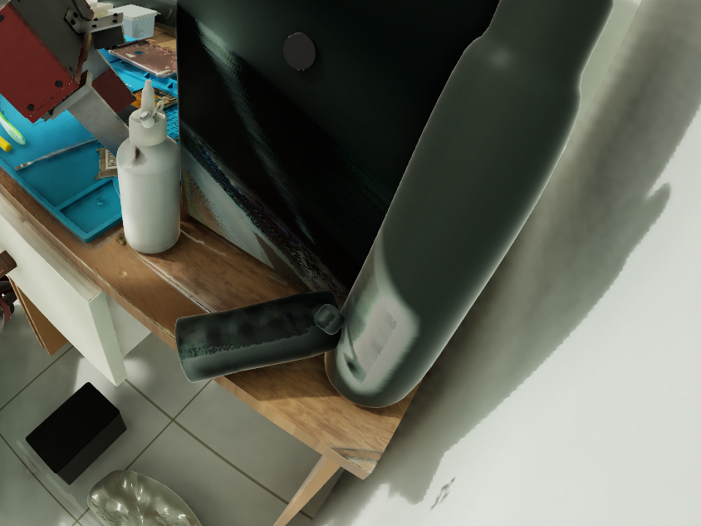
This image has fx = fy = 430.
From where this photo was taken, how far away is the pink phone housing at [166, 66]? (Unit: m) A rough figure will do.
0.48
distance the dark heat gun at [394, 343] and the pink phone housing at [166, 66]
(Unit: m) A rough figure will do.
0.48
Between the dark heat gun at [394, 343] and the white desk drawer at [100, 332], which is nearer the lens?
dark heat gun
Identify whichever of point [156, 31] and point [200, 392] lies farther from the camera.
point [200, 392]
What's the z-distance of the white squeeze bottle at [136, 167] from the camera? (Unit: m) A rough figure will do.
0.24
Work out how far point [409, 317] is from the camera's viewpoint. (Unit: m) A rough figure will do.
0.19
